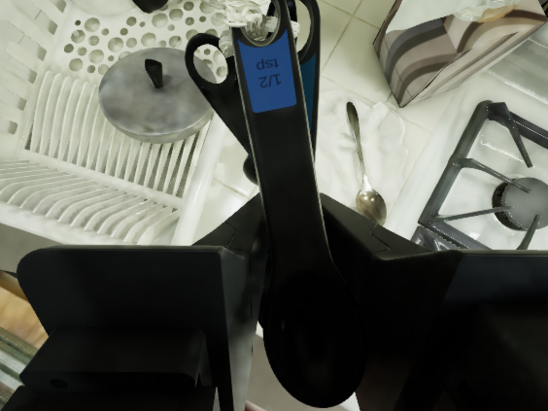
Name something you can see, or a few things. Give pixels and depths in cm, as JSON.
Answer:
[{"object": "metal spoon", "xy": [371, 205], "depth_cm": 40.5}, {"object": "measuring spoons", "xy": [301, 329], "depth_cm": 7.2}, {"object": "silver pot lid", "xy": [144, 94], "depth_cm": 35.0}, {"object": "white dish rack", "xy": [45, 191], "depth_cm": 31.7}]

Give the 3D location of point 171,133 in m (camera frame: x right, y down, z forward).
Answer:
(-0.128, -0.089, 0.338)

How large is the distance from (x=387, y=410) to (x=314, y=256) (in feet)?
0.113

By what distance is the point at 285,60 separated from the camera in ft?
0.285

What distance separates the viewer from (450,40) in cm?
30.0

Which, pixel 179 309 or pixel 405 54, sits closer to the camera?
pixel 179 309

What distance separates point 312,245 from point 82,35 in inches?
21.72

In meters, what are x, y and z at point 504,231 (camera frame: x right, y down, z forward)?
(0.358, 0.041, 0.443)

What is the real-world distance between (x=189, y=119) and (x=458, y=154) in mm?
393

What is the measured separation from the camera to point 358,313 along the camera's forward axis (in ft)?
0.215

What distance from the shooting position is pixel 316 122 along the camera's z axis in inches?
4.02

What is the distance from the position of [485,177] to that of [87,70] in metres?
0.652

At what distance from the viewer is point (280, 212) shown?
0.242ft

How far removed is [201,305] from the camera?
41 millimetres

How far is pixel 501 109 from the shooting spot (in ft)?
1.367

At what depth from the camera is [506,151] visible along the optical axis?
46.0 centimetres

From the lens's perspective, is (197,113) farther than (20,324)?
No

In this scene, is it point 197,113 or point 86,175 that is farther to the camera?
point 86,175
